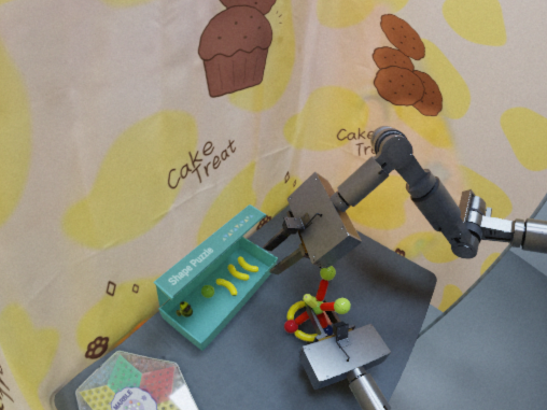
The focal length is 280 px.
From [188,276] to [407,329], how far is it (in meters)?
0.591

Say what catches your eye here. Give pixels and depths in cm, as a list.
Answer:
- green puzzle box [192, 274]: 51.8 cm

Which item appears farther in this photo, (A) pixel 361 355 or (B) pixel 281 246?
(B) pixel 281 246

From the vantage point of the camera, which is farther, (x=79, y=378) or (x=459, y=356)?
(x=459, y=356)

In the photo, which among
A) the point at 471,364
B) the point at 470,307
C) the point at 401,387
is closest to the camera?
the point at 401,387

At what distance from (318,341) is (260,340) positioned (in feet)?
0.560

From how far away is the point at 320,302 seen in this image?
23.69 inches

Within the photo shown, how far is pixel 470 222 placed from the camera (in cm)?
53.3

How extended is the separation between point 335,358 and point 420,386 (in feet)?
3.879

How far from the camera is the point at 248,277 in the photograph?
0.729 metres

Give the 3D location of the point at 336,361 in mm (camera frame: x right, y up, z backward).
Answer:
(117, -295, -469)

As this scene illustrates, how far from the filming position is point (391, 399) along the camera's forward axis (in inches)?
43.81

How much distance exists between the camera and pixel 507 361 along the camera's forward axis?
1.227 m

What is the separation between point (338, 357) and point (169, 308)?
404 mm

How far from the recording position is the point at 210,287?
66.9cm

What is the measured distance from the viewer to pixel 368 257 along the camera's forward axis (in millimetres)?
856

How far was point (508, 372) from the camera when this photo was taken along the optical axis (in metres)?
1.160

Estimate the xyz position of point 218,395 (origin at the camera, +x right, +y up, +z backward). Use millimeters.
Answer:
(-119, -408, -503)
